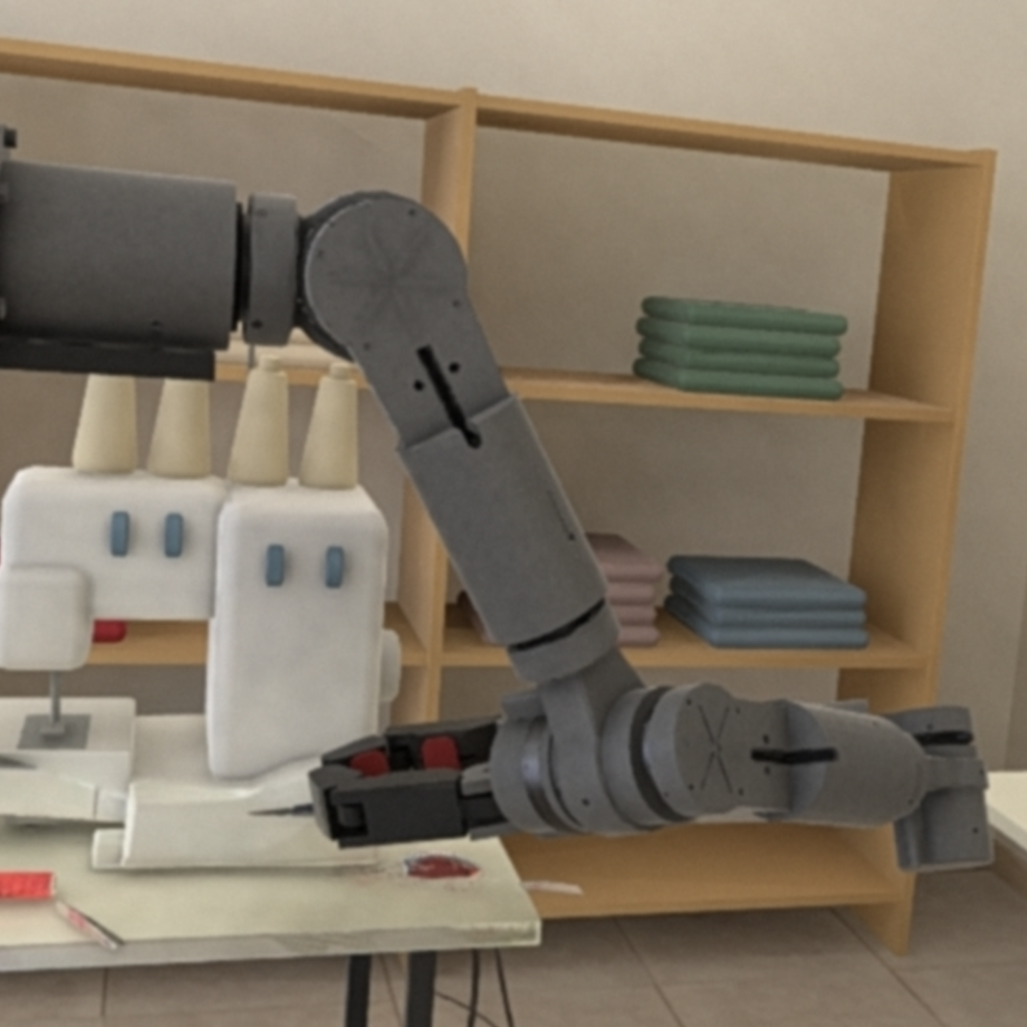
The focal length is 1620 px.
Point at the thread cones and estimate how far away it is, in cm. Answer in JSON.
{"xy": [266, 456], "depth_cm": 134.3}
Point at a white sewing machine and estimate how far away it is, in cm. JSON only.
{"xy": [324, 643], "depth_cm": 127.5}
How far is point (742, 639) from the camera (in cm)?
285.8
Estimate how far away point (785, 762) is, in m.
1.009
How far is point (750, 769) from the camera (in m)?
0.933
